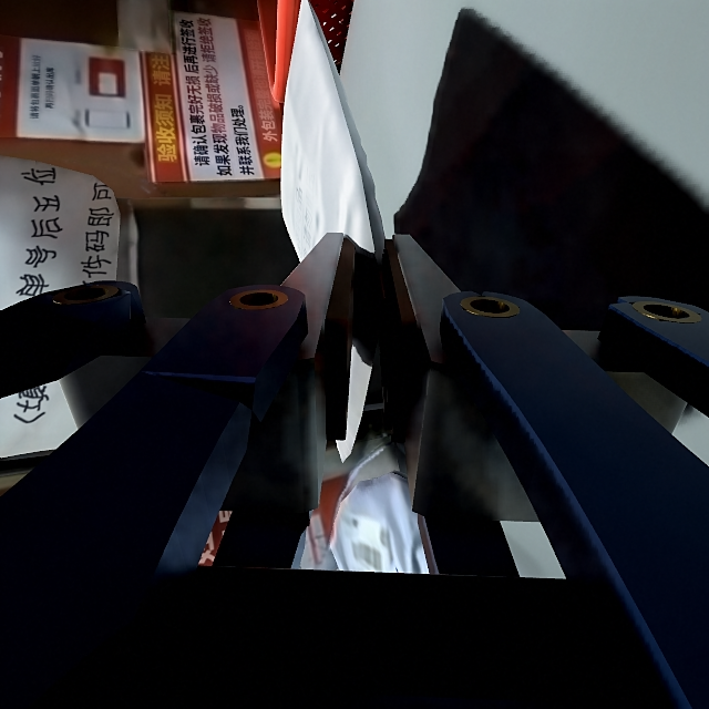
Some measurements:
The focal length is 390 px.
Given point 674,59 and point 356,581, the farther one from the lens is point 674,59.
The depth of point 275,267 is 325 millimeters.
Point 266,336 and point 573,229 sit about 153 millimeters from each other.
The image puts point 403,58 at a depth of 269 millimeters.
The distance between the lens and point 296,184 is 174 millimeters.
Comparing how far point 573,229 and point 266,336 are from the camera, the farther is point 573,229.
